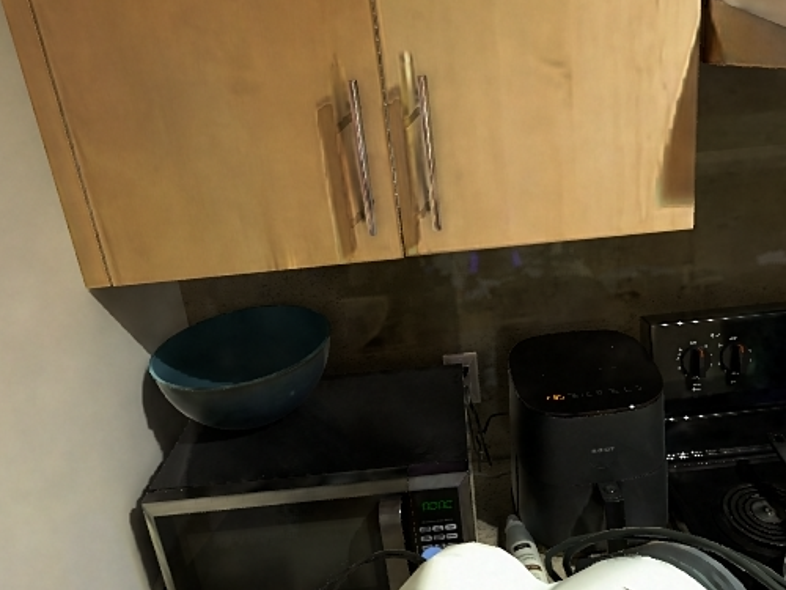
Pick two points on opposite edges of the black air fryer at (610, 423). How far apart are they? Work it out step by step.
Physical span ≈ 25.8 cm
Opposite edges: (511, 426), (664, 422)
Span in pixels = √((664 − 511)² + (426 − 422)²) = 153 px
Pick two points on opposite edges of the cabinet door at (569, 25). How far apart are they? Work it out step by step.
Physical span ≈ 41.3 cm
Opposite edges: (377, 25), (701, 25)
Span in pixels = 701 − 377 = 324 px
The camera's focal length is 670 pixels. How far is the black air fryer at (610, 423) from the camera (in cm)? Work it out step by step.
Distance = focal length × physical span ÷ span in pixels = 670 × 25.8 ÷ 153 = 113.0 cm
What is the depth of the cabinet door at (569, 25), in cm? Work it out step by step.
Distance = focal length × physical span ÷ span in pixels = 670 × 41.3 ÷ 324 = 85.4 cm
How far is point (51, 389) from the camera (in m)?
0.827
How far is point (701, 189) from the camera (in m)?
1.244
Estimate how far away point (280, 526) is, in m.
0.975
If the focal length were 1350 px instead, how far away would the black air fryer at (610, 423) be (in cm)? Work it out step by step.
Distance = focal length × physical span ÷ span in pixels = 1350 × 25.8 ÷ 153 = 227.6 cm
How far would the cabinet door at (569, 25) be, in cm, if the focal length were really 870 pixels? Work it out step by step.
Distance = focal length × physical span ÷ span in pixels = 870 × 41.3 ÷ 324 = 110.9 cm
